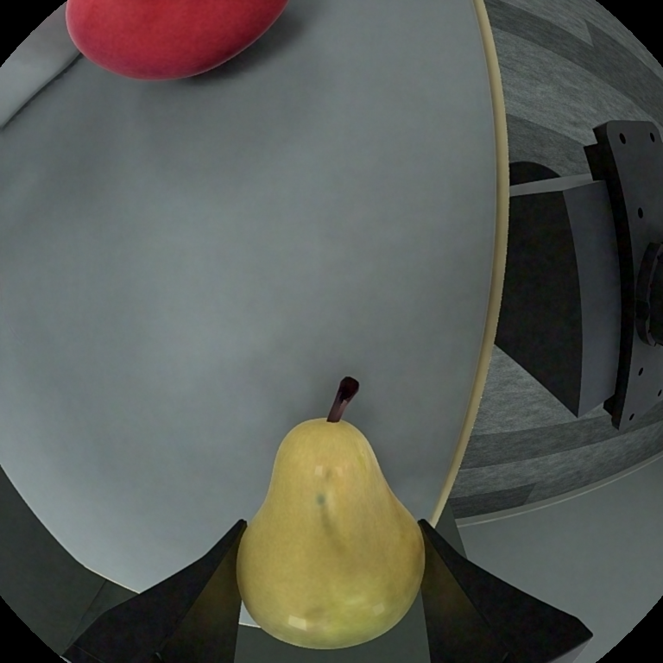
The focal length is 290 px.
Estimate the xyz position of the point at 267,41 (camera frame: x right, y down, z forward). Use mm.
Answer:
(-27, -121, 77)

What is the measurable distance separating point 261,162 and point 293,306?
0.194 ft

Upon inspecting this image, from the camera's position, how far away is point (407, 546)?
7.5 cm

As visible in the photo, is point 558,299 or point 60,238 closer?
point 60,238

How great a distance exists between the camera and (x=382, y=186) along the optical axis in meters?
0.10

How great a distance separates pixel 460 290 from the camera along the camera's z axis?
0.11 meters

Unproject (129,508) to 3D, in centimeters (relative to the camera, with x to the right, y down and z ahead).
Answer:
(-17.3, 15.2, 17.6)

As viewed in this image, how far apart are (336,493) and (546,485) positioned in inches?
76.42

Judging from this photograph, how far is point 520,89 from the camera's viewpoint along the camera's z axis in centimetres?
62.9

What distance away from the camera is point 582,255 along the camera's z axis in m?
0.10

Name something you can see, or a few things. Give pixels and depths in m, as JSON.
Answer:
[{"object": "yellow fruit", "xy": [350, 552], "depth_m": 0.066}]

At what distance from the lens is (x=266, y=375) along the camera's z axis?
12.6 centimetres

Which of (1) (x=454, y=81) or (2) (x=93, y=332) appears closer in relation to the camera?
(1) (x=454, y=81)

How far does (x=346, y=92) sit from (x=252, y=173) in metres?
0.05

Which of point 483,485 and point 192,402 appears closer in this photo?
point 192,402

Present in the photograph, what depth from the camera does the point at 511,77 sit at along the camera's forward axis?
2.017 feet

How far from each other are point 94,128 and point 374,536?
210 millimetres

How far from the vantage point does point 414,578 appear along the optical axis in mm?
69
